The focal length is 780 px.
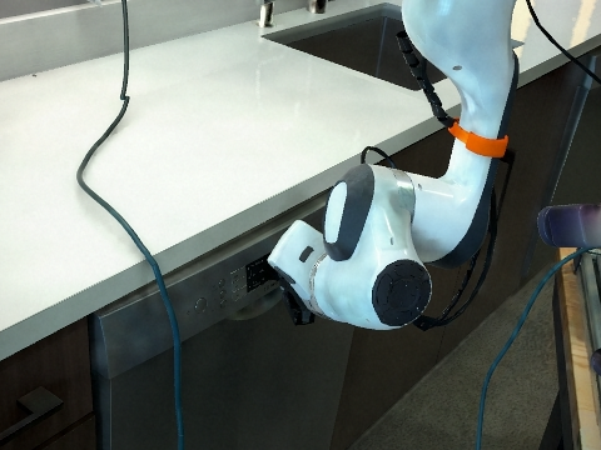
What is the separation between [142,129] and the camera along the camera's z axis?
125.9cm

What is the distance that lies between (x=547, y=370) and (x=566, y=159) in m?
0.60

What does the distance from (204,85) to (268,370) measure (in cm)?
54.2

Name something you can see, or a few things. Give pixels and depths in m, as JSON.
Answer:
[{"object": "cord", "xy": [94, 195], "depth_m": 1.007}]

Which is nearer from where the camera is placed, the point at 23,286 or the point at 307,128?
the point at 23,286

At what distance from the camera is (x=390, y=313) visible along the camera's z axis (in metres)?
0.80

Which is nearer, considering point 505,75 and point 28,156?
point 505,75

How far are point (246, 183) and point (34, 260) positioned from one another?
336 mm

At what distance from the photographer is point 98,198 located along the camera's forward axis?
1.00 metres

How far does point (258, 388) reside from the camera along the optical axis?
4.178 feet

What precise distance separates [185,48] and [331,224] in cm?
89.1

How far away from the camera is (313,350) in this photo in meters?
1.39

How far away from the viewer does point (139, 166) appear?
1147 millimetres

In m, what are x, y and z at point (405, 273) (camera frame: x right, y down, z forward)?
(0.106, 0.049, 0.792)

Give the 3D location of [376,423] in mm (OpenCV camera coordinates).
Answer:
(189, 495, 1945)

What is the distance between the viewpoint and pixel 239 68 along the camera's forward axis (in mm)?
1549

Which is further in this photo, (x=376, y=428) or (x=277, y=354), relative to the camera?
(x=376, y=428)

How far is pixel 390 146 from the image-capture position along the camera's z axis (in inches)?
52.82
